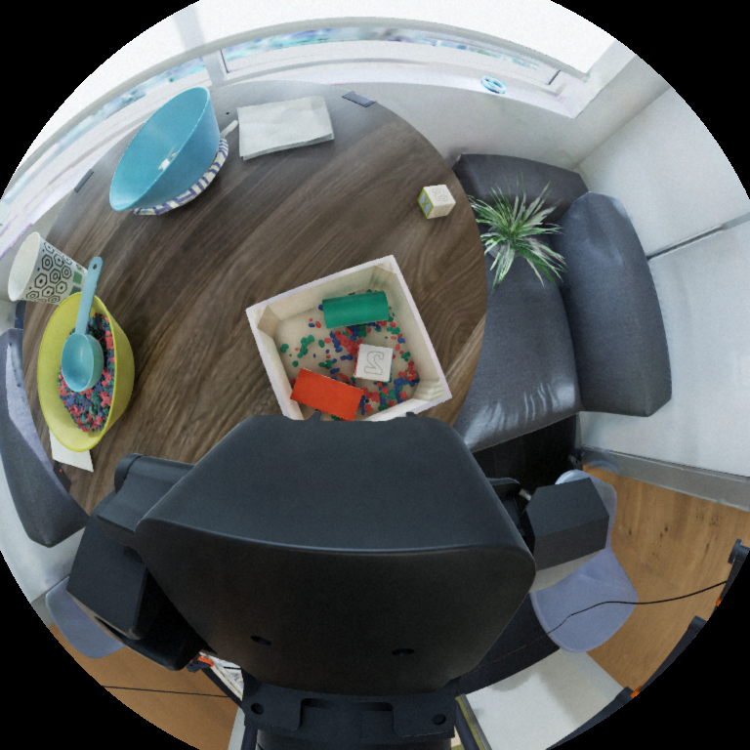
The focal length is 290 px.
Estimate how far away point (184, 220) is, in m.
0.264
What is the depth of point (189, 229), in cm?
26.5
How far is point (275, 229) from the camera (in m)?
0.278
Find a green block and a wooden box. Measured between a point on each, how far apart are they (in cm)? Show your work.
Green block: at (366, 302), depth ≈ 25.3 cm
Wooden box: at (269, 319), depth ≈ 23.5 cm
Offset across the image ≈ 8.7 cm
Depth offset = 25.3 - 23.5 = 1.8 cm
Total distance = √(offset across the image² + depth offset²) = √(8.7² + 1.8²) = 8.9 cm
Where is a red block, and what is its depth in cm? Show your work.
Pixel: (340, 395)
Edges: (295, 382), (358, 406)
Size in the image = √((358 - 295)² + (406 - 382)²) = 67 px
Real size ≈ 5.9 cm
Distance from the camera = focal length × real size / size in the image = 290 × 5.9 / 67 = 25.5 cm
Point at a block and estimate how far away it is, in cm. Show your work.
Pixel: (378, 363)
Edges: (355, 360), (391, 365)
Size in the image = √((391 - 355)² + (365 - 360)²) = 36 px
Real size ≈ 3.2 cm
Distance from the camera = focal length × real size / size in the image = 290 × 3.2 / 36 = 25.8 cm
